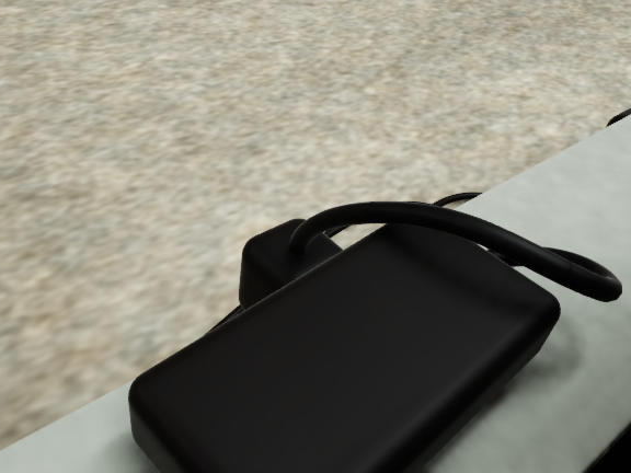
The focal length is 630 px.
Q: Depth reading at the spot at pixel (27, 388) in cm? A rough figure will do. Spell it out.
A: Sixty-six centimetres
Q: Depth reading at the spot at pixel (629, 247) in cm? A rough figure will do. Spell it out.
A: Twenty-nine centimetres
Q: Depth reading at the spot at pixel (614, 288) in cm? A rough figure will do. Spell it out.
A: Twenty centimetres
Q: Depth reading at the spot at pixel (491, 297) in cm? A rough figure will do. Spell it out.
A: Twenty-one centimetres
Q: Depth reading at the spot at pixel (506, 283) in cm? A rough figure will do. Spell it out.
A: Twenty-one centimetres
